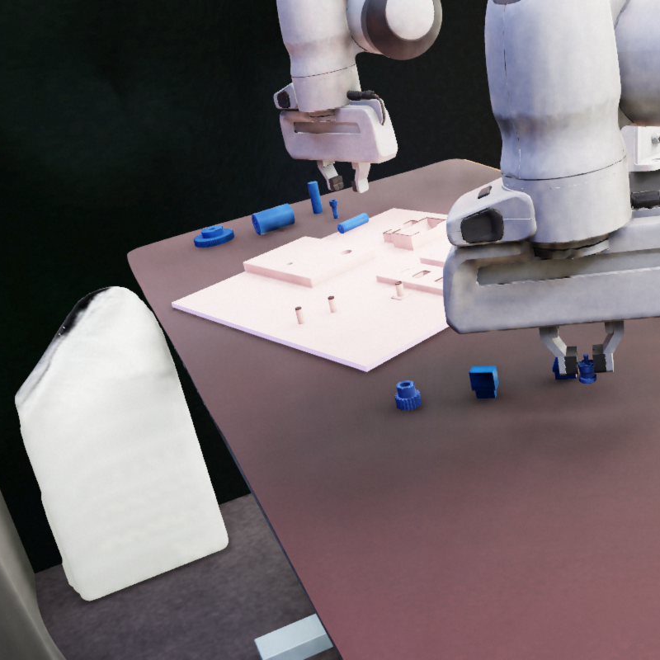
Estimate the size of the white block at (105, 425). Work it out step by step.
True size ≈ 63.1 cm
Endpoints: (70, 311), (152, 576)
Size in pixels = √((152 - 70)² + (576 - 311)²) = 277 px
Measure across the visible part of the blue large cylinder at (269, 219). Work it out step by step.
True size ≈ 6.4 cm
Endpoints: (253, 225), (293, 212)
Size in pixels = √((293 - 253)² + (225 - 212)²) = 42 px
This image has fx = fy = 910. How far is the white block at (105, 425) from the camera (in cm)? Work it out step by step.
Depth = focal length · true size / size in pixels = 910 · 63.1 / 277 = 207.3 cm
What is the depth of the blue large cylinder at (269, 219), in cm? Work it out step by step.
Depth = focal length · true size / size in pixels = 910 · 6.4 / 42 = 138.7 cm
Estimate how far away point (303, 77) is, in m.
1.19
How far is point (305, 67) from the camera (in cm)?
118.5
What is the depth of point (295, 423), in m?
0.81
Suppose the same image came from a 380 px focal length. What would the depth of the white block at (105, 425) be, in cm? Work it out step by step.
Depth = focal length · true size / size in pixels = 380 · 63.1 / 277 = 86.6 cm
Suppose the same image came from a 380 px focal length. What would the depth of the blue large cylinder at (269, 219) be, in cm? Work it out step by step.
Depth = focal length · true size / size in pixels = 380 · 6.4 / 42 = 57.9 cm
